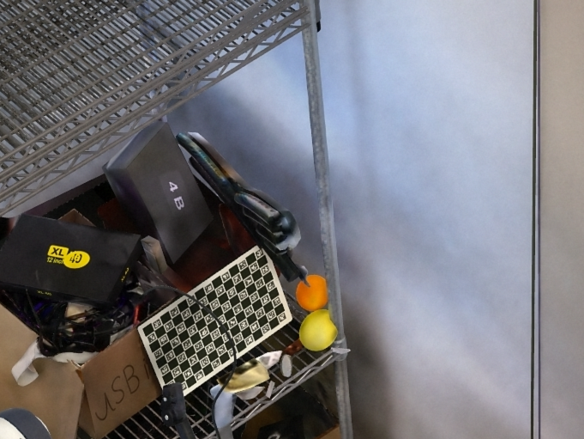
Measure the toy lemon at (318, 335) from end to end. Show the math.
Actual span ≈ 7.0 cm
Edges: (309, 314), (324, 348)
Span in the image = √((324 - 309)² + (348 - 314)²) = 37 px
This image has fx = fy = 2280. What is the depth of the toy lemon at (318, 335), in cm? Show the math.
Depth = focal length · actual span / span in the image = 2280 · 7.0 / 37 = 431.4 cm
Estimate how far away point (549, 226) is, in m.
3.69
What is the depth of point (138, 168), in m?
4.25
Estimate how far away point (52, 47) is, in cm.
373.5
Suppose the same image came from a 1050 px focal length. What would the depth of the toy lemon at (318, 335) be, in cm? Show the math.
Depth = focal length · actual span / span in the image = 1050 · 7.0 / 37 = 198.6 cm
